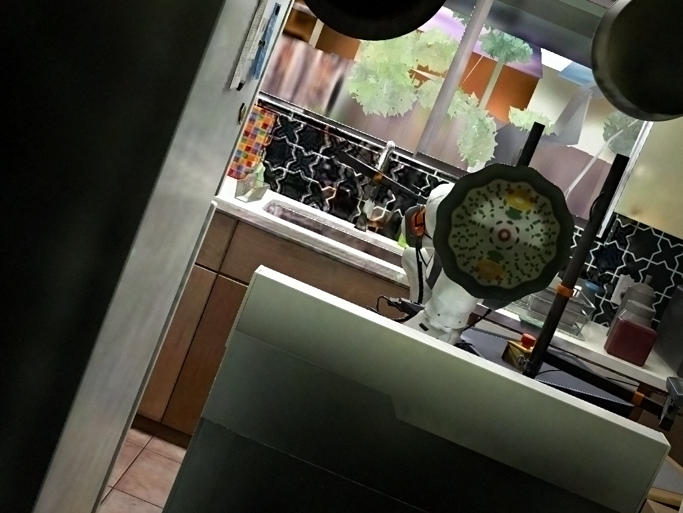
1. How much distance separates the camera from the blue note located at column 267, row 37?
About 2.08 m
2. What is the depth separation between the spot at pixel column 219, row 369 and the dark red container located at column 629, row 335, the farther of the two?
About 1.69 m
3. What's the z-distance of the decorative plate located at column 503, row 256 from the camera?
About 1.52 m
4. Depth reading at the spot at pixel column 55, row 393?
About 1.69 m
5. Would you say the white paper note located at column 239, row 69 is behind the spot at pixel column 529, row 181, depth-wise, from the camera's view?
Yes
